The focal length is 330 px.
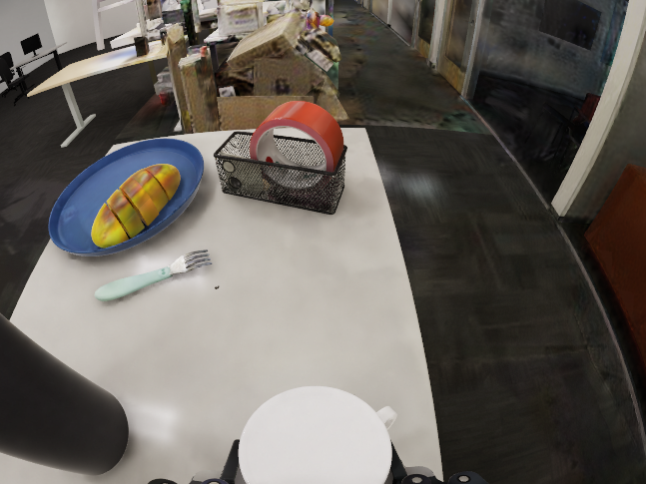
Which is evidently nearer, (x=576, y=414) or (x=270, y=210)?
(x=270, y=210)

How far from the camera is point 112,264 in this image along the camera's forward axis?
1.041 ft

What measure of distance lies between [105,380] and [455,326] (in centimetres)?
147.9

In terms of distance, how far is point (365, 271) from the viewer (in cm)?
32.4

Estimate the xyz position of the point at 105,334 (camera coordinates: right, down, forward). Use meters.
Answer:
(-0.211, 0.092, 0.260)

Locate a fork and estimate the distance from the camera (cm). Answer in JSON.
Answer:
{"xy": [142, 279], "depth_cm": 29.7}

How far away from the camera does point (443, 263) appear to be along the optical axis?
167.8 centimetres

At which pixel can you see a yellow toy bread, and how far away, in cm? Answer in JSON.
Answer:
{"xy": [140, 193], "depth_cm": 34.4}

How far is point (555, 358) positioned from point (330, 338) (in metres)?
1.623

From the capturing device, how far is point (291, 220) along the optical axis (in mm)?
370

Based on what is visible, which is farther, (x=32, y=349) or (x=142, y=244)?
(x=142, y=244)

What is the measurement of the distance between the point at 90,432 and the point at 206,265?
202 millimetres

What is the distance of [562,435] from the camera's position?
1022 millimetres

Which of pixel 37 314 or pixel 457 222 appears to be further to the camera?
pixel 457 222

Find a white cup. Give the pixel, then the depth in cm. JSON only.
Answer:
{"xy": [332, 469], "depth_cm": 11.1}

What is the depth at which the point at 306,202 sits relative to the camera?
377 mm

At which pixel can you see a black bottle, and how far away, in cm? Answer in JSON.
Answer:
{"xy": [77, 421], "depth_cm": 14.3}

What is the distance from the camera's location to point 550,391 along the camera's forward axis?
1173mm

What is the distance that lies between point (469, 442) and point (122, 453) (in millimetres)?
1326

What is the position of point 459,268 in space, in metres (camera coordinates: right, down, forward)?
(0.739, 0.145, 1.657)

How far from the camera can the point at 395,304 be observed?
0.299 metres

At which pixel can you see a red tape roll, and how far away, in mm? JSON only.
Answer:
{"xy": [330, 136], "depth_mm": 327}
